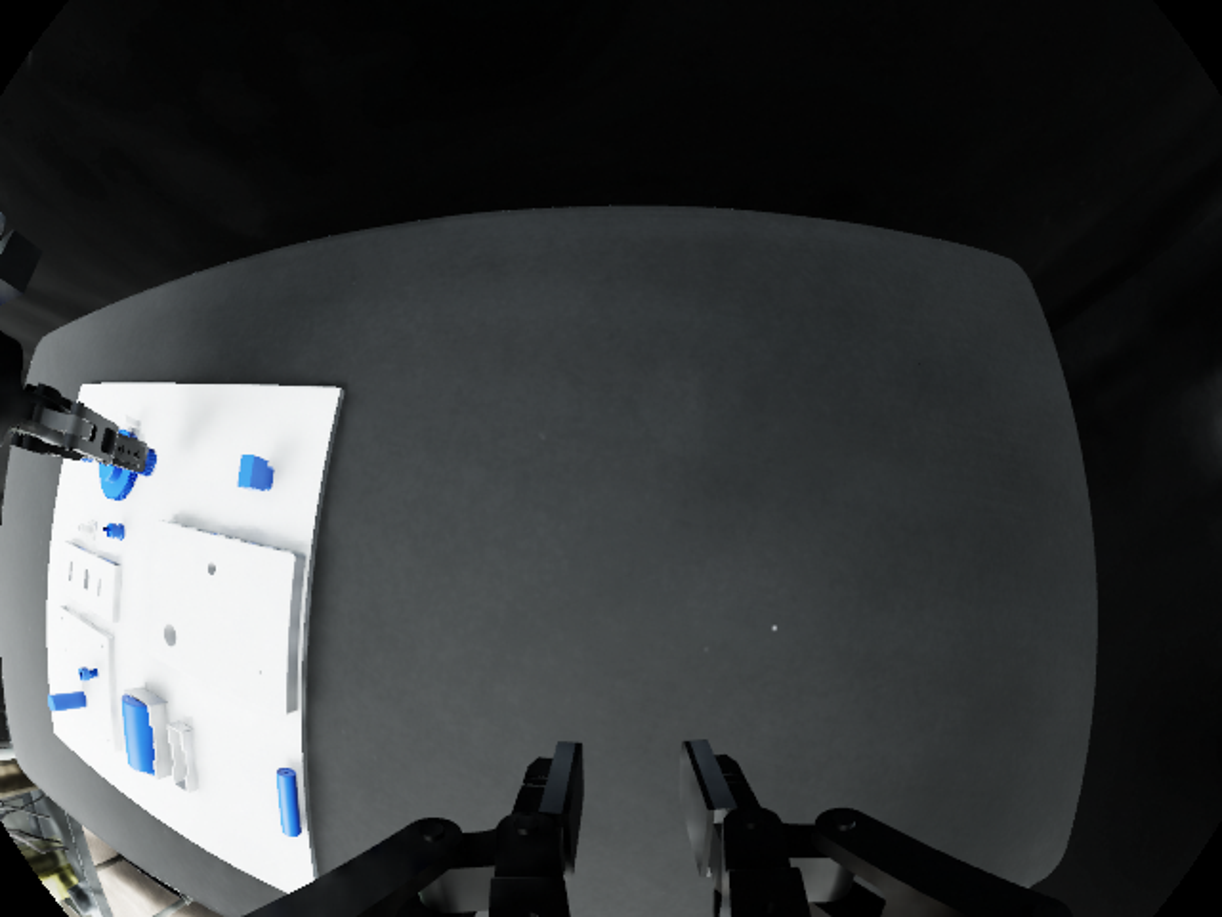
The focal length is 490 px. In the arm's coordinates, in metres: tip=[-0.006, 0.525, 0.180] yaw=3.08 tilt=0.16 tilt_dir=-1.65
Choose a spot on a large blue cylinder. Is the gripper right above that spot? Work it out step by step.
Large blue cylinder: at (134, 736)
Spot straight below the gripper: (620, 675)
Offset right in the image ~ -0.361 m
Offset up in the image ~ -0.099 m
Image right, in the arm's axes = (cos(yaw), sin(yaw)) = (cos(3.08), sin(3.08)) = (-0.998, 0.062)
Image up, in the arm's axes = (-sin(yaw), cos(yaw)) = (-0.062, -0.998)
Move = offset right * image right + offset up * image up = -0.361 * (-0.998, 0.062) + (-0.099) * (-0.062, -0.998) = (0.366, 0.076) m
New position = tip + move = (-0.006, 0.525) + (0.366, 0.076) = (0.360, 0.601) m
Distance to move = sqrt(0.366**2 + 0.076**2) = 0.374 m
Lined up (within 0.02 m)? 0.374 >= 0.02, so no
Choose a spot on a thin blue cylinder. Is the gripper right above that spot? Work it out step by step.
Thin blue cylinder: at (289, 791)
Spot straight below the gripper: (620, 675)
Offset right in the image ~ -0.211 m
Offset up in the image ~ -0.100 m
Image right, in the arm's axes = (cos(yaw), sin(yaw)) = (cos(3.08), sin(3.08)) = (-0.998, 0.062)
Image up, in the arm's axes = (-sin(yaw), cos(yaw)) = (-0.062, -0.998)
Move = offset right * image right + offset up * image up = -0.211 * (-0.998, 0.062) + (-0.100) * (-0.062, -0.998) = (0.217, 0.087) m
New position = tip + move = (-0.006, 0.525) + (0.217, 0.087) = (0.211, 0.612) m
Distance to move = sqrt(0.217**2 + 0.087**2) = 0.234 m
Lined up (within 0.02 m)? 0.234 >= 0.02, so no
